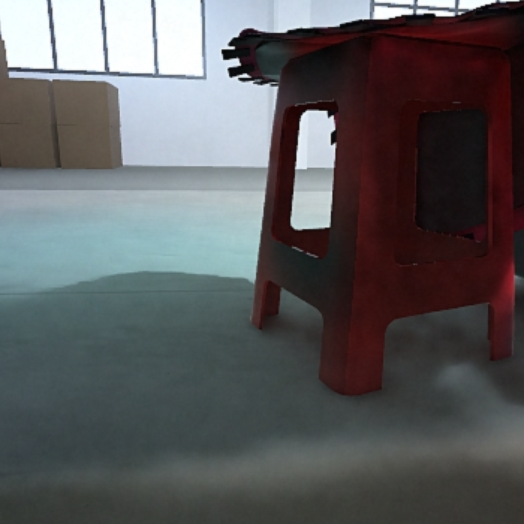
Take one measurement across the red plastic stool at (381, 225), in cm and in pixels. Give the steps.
Real size ≈ 47.4 cm
Endpoints: (381, 33), (381, 372)
Apparent size = 372 - 33 = 339 px
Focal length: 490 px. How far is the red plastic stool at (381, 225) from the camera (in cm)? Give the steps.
Depth = focal length · real size / apparent size = 490 · 47.4 / 339 = 68.5 cm
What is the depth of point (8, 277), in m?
1.29
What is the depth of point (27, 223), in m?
2.09
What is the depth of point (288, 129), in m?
0.93
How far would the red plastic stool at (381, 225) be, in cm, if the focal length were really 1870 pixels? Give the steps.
Depth = focal length · real size / apparent size = 1870 · 47.4 / 339 = 261.5 cm
